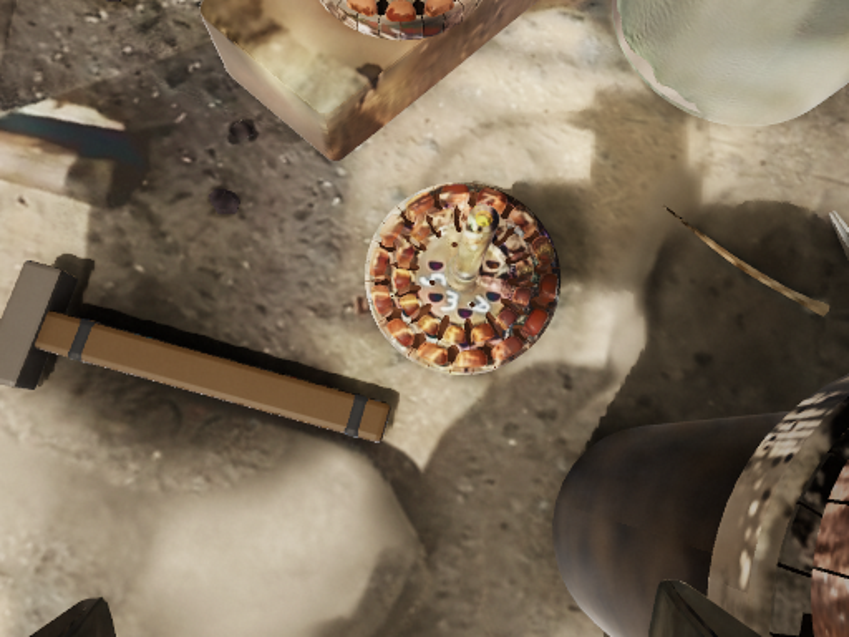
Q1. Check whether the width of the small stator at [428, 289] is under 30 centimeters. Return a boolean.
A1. true

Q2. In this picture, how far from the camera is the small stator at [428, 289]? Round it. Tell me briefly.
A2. Maybe 43 centimeters.

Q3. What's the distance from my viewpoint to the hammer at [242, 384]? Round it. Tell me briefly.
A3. 41 centimeters from the camera.

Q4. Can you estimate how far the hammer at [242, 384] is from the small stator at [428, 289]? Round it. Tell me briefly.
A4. Close to 14 centimeters.

